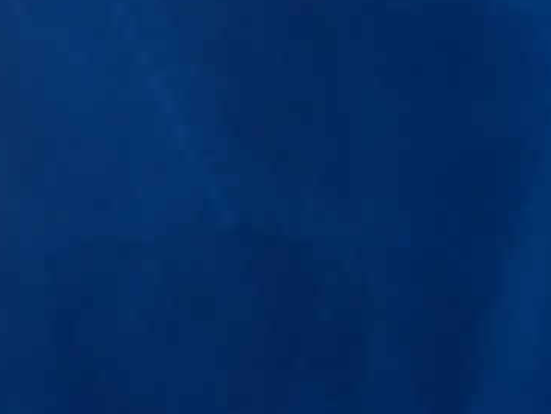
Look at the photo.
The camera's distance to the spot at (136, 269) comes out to 3.4 cm.
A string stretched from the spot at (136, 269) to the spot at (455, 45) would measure 1.2 cm.
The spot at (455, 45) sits 2.7 cm from the camera.
